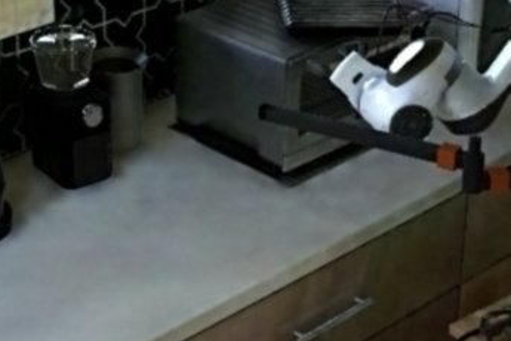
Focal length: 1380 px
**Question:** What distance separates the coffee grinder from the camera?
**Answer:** Maybe 8.4 ft.

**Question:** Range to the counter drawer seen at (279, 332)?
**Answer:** About 7.8 ft.

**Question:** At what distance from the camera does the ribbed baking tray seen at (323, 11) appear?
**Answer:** That's 8.7 ft.

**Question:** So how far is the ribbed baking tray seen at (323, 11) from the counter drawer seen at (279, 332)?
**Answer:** About 2.1 ft.

